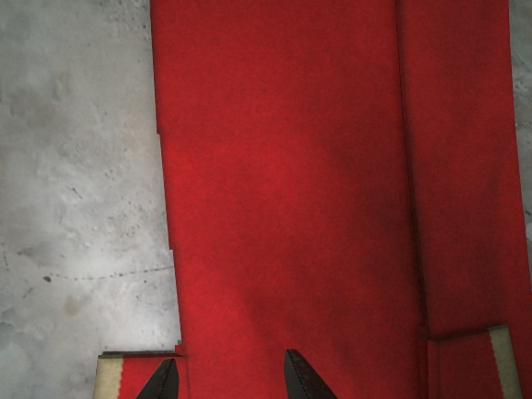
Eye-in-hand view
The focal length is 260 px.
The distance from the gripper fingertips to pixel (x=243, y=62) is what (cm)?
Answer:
16.4 cm.
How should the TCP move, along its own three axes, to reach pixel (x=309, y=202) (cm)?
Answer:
5.4 cm to the right, 2.6 cm up, 8.9 cm forward.
